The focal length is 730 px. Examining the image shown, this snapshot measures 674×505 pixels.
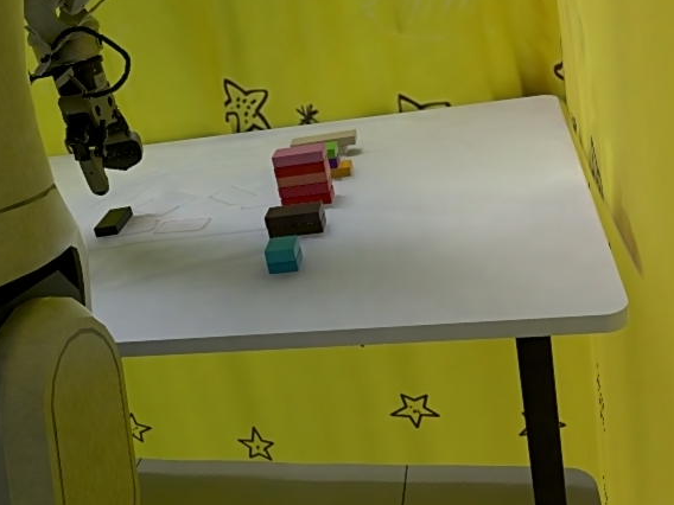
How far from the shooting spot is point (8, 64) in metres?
0.416

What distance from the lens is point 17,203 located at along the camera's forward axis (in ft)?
1.380

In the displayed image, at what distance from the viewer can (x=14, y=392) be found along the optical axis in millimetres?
406

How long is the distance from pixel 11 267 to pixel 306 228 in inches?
15.73

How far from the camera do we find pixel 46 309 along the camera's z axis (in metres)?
0.446

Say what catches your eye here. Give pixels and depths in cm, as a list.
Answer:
- dark brown block (298, 216): 76.7 cm

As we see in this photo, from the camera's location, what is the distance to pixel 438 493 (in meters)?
1.437

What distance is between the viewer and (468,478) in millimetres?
1458

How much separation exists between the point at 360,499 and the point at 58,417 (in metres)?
1.114

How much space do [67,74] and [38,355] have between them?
0.454m

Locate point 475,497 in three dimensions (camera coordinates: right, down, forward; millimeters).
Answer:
(251, 446, 1414)

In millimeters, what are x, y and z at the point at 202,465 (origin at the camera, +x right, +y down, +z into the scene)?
(-293, 456, 1619)

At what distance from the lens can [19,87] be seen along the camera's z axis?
1.408 ft

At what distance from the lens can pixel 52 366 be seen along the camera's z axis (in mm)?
425
